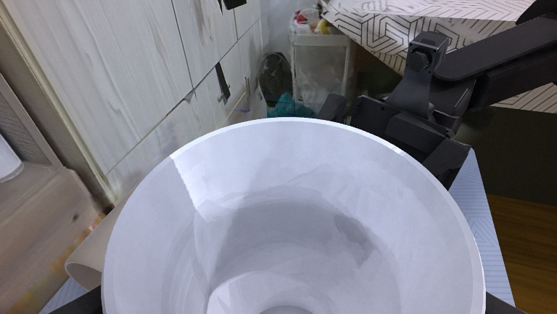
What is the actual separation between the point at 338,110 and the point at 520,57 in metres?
0.219

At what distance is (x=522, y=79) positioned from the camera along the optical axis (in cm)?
35.8

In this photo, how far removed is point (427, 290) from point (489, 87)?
0.362 m

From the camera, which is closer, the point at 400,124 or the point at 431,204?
the point at 431,204

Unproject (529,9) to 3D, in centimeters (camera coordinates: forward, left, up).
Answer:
(38.6, -31.8, 18.8)

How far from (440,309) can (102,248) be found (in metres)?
0.252

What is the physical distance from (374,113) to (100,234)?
28.2 cm

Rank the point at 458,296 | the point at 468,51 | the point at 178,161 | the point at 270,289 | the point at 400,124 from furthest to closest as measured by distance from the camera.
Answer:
1. the point at 468,51
2. the point at 400,124
3. the point at 270,289
4. the point at 178,161
5. the point at 458,296

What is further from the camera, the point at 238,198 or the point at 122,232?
the point at 238,198

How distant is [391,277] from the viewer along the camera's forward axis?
0.107 m

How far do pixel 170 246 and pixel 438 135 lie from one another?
24.3cm

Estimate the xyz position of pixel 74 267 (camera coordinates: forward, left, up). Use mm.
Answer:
(269, 181, -97)

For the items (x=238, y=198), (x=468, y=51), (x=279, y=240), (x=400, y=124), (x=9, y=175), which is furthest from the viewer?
(x=9, y=175)

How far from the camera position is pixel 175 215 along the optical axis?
9.8 cm

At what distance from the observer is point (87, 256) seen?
0.240 meters

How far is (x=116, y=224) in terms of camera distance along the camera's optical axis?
7.4cm

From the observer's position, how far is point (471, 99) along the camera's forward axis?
1.288 ft

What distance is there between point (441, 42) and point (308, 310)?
0.772 ft

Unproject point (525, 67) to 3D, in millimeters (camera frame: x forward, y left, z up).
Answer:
(342, -278, 100)

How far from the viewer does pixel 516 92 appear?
1.240 ft

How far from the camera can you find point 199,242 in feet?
0.374

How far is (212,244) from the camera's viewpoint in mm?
121
